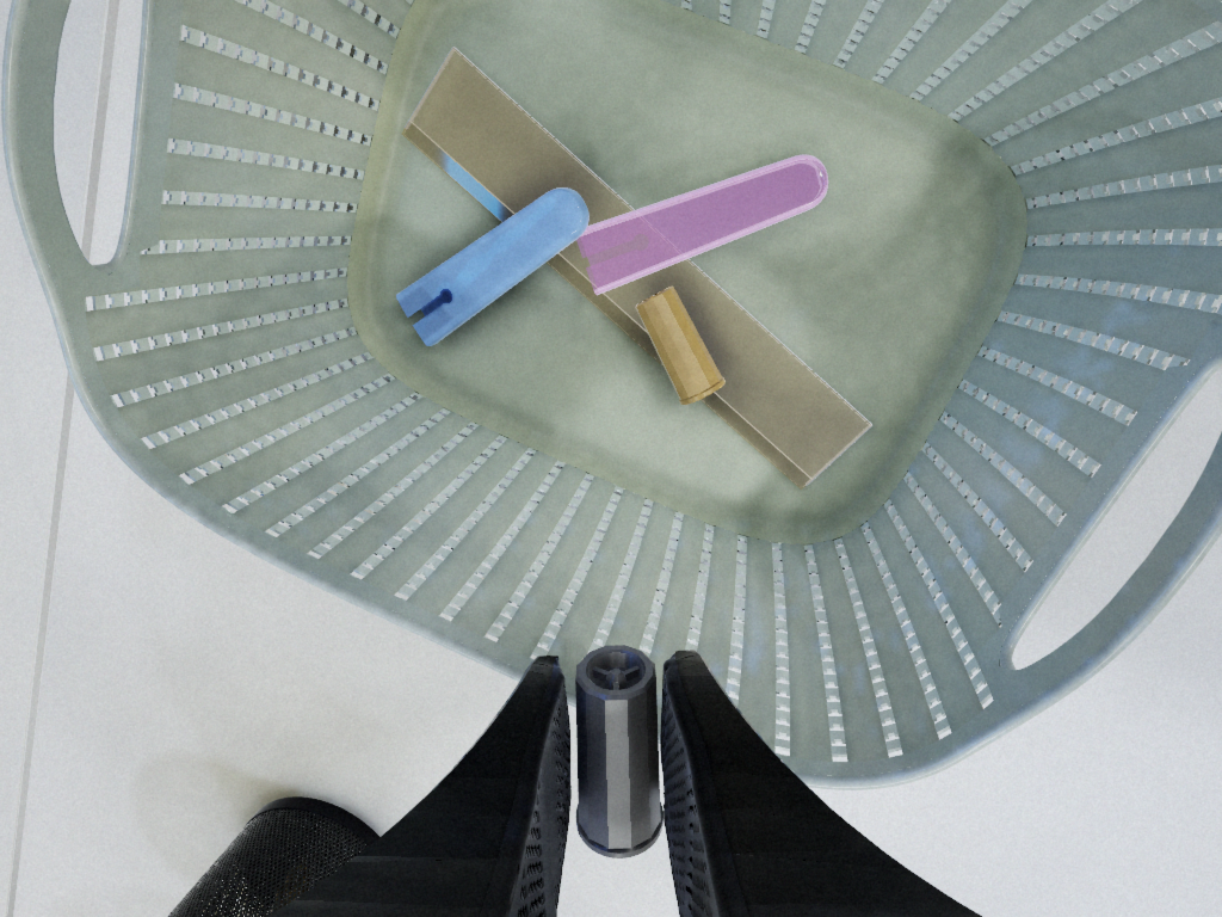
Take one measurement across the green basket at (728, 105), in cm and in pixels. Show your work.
Actual size ~ 22.6 cm
Edges: (77, 395), (1196, 395)
Apparent size = 1196 - 77 = 1119 px
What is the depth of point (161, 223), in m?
0.16
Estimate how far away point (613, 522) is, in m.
0.21
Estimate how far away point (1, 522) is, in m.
0.30
